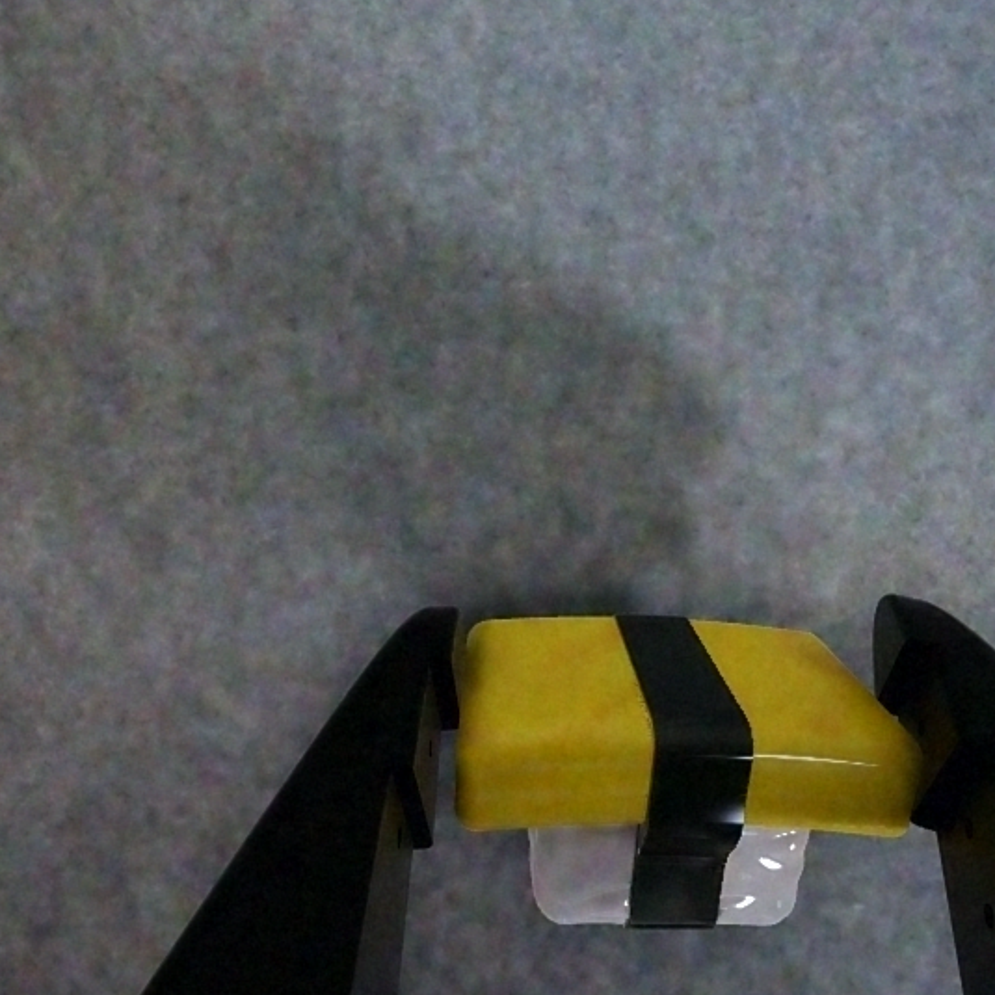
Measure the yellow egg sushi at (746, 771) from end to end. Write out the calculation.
Actual span ≈ 4.1 cm
Opposite edges: (455, 771), (920, 771)
Span in pixels = 920 − 455 = 465 px
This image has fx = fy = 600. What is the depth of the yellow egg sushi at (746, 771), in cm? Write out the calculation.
Distance = focal length × actual span ÷ span in pixels = 600 × 4.1 ÷ 465 = 5.3 cm
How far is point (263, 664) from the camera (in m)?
0.086
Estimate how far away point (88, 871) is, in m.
0.085
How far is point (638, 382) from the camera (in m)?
0.086
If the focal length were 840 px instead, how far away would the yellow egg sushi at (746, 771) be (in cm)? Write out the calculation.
Distance = focal length × actual span ÷ span in pixels = 840 × 4.1 ÷ 465 = 7.4 cm
